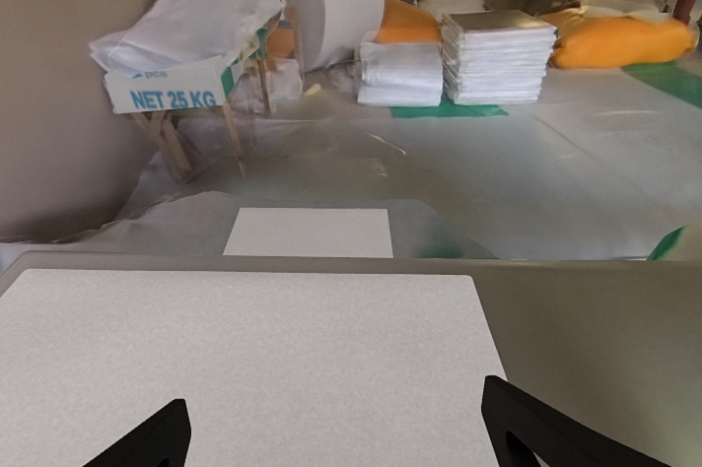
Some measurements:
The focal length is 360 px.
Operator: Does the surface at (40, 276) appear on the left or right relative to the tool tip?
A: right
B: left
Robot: B: left
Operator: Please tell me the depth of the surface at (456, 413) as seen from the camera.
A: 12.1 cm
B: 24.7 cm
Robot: B: 24.7 cm
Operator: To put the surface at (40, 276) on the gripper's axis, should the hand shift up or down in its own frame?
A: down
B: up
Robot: A: down
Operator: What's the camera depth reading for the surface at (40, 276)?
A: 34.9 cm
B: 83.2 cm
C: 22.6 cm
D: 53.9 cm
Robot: A: 34.9 cm
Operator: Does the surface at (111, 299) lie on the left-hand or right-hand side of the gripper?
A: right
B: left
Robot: B: left
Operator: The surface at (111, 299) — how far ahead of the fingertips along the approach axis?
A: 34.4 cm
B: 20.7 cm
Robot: B: 20.7 cm
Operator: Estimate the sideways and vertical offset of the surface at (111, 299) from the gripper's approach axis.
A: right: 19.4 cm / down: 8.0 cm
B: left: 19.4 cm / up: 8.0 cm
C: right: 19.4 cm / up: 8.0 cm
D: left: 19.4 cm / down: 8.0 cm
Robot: D: left: 19.4 cm / down: 8.0 cm
